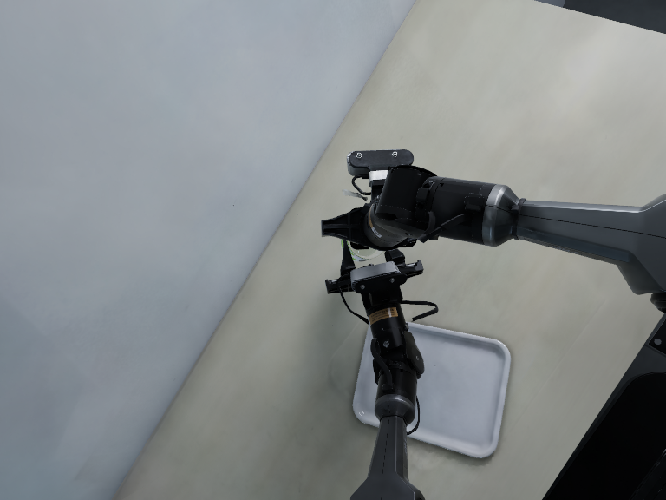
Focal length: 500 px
How much farther from the camera is point 313,300 than point 71,205? (Unit: metres) Leave out the unit.
Answer:
0.316
How much farther from the camera is point 84,443 than point 645,328? (Unit: metres) Leave out the unit.
Answer:
0.213
How far does the camera sit from point 231,256? (Unit: metres) Leave out the unit.
Answer:
1.045
Looking from the camera, how much further away is point 226,295 than point 216,46? (Unit: metres) Leave out the unit.
Answer:
0.327
Find the distance between point 71,205 and point 645,328. (Unit: metres) Leave out the unit.
Answer:
0.878
